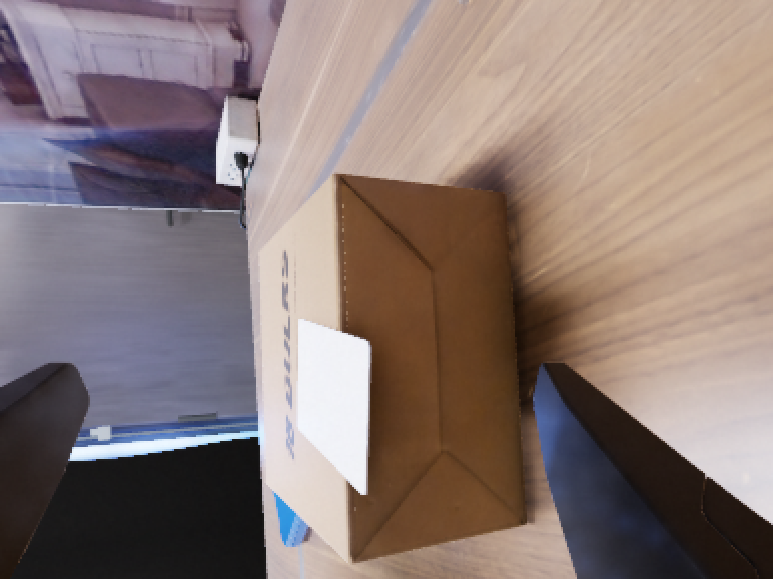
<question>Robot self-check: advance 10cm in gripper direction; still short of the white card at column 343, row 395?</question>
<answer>no</answer>
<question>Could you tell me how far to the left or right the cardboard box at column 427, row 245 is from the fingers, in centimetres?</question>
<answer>I'd say 3.0cm right.</answer>
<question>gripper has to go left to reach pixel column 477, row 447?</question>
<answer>no</answer>
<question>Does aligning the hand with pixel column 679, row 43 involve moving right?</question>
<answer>yes</answer>
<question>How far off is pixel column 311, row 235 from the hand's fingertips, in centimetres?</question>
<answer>It's 14.3cm.</answer>
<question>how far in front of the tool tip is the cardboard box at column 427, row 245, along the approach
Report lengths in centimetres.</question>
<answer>Estimated 12.5cm.</answer>
